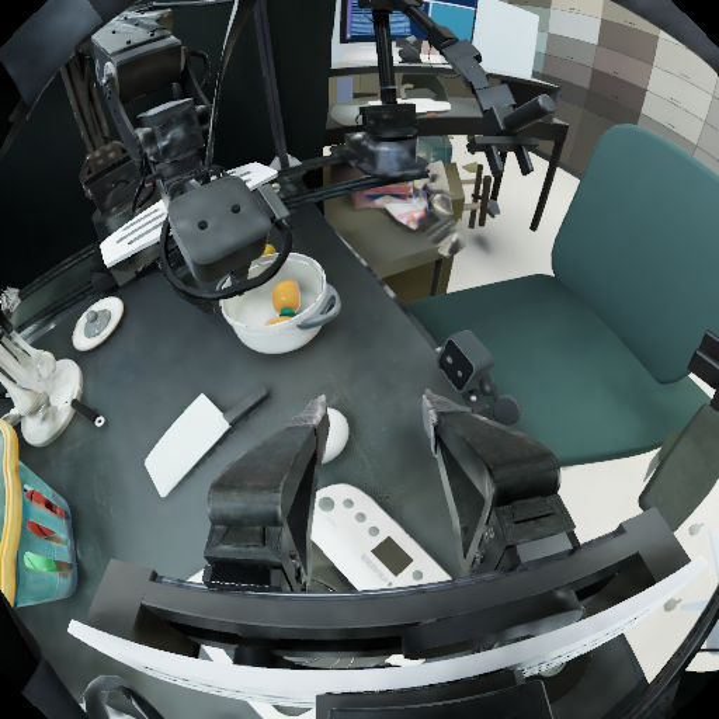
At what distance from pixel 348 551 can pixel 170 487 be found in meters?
0.181

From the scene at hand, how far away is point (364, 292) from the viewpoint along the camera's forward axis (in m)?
0.401

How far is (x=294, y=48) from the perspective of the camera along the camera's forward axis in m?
0.458

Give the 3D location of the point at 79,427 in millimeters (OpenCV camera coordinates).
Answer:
(-349, 85, 296)

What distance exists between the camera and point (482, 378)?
296 mm

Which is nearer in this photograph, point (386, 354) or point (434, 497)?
point (434, 497)

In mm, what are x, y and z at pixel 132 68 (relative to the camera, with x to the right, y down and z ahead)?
(-132, -170, 102)

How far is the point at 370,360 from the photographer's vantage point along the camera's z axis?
1.122ft

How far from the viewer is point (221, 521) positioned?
70 mm

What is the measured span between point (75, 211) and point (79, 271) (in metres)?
0.143

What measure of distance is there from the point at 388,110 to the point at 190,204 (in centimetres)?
54.4

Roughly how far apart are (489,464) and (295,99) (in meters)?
0.777

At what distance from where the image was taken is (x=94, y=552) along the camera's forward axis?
0.215 meters

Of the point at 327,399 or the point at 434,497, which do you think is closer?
the point at 434,497

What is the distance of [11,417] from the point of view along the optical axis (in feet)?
0.845

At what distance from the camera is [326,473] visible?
274 millimetres

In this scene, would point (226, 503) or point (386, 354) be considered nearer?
point (226, 503)
